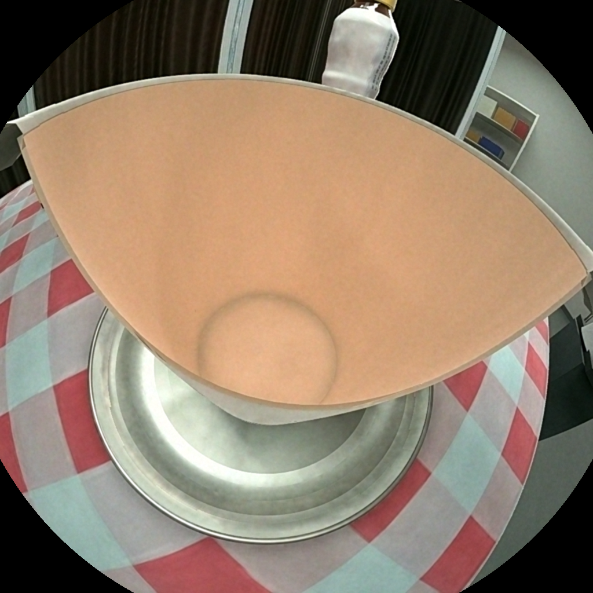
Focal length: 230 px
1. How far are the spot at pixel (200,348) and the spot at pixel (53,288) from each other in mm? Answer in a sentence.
Going straight from the spot at pixel (200,348) to the spot at pixel (53,288) covers 110 mm.
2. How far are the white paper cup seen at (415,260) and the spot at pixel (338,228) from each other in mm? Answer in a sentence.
Going straight from the white paper cup seen at (415,260) to the spot at pixel (338,228) covers 28 mm.
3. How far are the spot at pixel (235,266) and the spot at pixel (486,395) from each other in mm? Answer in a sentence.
Going straight from the spot at pixel (235,266) to the spot at pixel (486,395) covers 150 mm.
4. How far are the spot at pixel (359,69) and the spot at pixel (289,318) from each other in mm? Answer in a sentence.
Going straight from the spot at pixel (359,69) to the spot at pixel (289,318) covers 221 mm.
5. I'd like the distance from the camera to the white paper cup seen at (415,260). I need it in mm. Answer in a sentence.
The white paper cup seen at (415,260) has a depth from the camera of 51 mm.
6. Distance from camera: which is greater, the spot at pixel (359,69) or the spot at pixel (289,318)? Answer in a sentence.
Of the spot at pixel (359,69) and the spot at pixel (289,318), the more remote from the camera is the spot at pixel (359,69).
